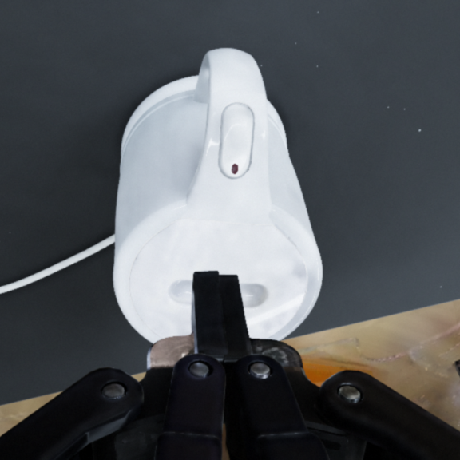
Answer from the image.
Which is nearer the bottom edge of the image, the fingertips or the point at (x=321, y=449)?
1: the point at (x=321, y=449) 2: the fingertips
1
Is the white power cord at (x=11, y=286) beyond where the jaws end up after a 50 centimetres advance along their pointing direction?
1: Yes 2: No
2
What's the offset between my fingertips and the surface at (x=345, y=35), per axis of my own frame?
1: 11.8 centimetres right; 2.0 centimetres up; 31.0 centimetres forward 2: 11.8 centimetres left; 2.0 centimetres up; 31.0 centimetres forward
1
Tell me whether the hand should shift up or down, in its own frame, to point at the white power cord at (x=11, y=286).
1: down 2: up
1
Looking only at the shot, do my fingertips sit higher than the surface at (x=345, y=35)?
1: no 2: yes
1
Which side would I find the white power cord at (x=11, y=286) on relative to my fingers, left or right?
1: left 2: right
1
